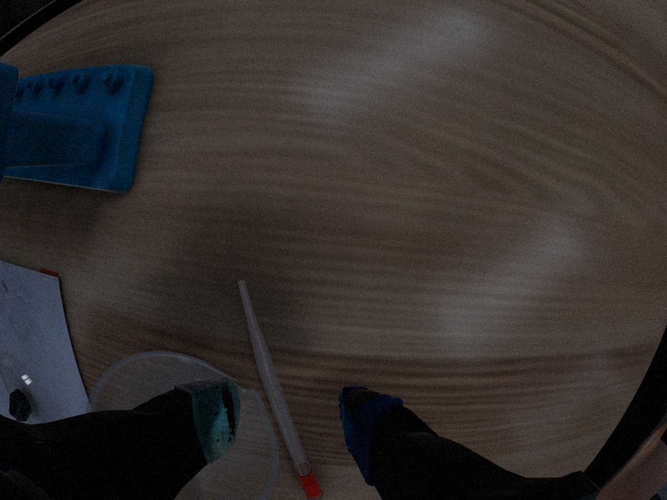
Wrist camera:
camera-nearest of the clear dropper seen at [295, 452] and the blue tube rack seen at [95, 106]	The blue tube rack
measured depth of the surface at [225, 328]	0.122 m
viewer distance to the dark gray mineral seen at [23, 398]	0.129 m
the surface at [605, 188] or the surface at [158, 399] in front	The surface at [158, 399]
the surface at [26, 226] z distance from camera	0.110 m
